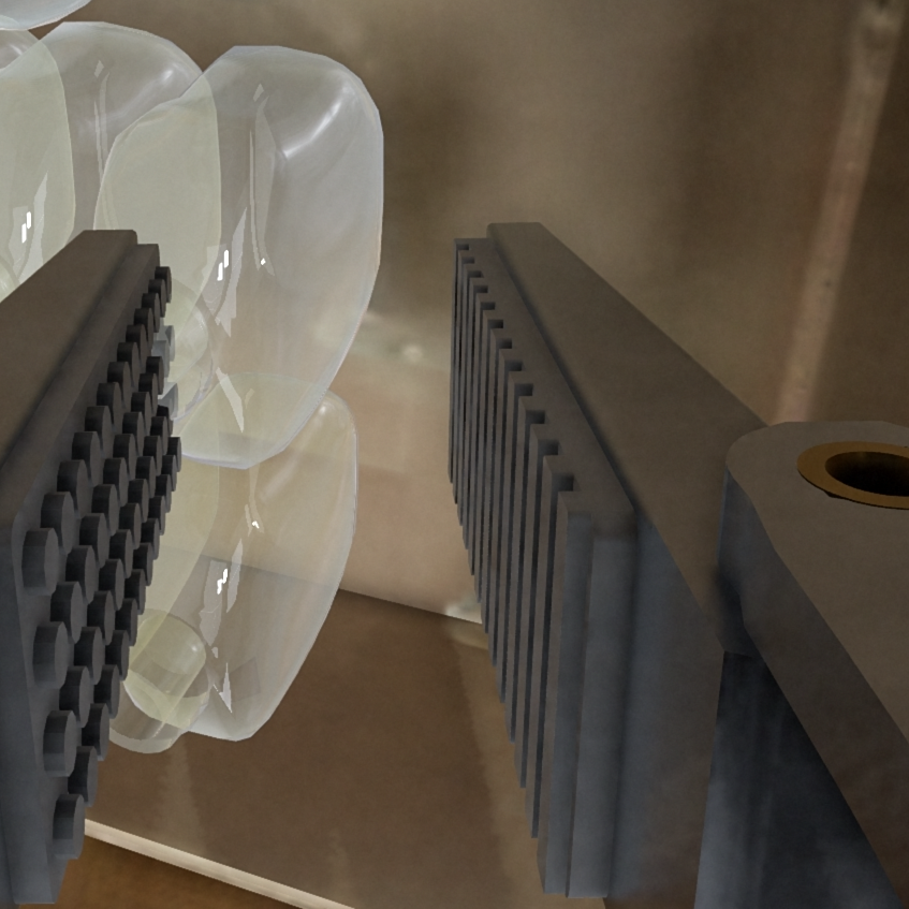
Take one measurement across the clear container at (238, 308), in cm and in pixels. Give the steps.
Physical size ≈ 4.1 cm
Opposite edges: (238, 46), (238, 468)
Apparent size = 468 - 46 = 422 px
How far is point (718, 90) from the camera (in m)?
0.120
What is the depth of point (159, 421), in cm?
9.9
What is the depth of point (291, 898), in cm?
12.9
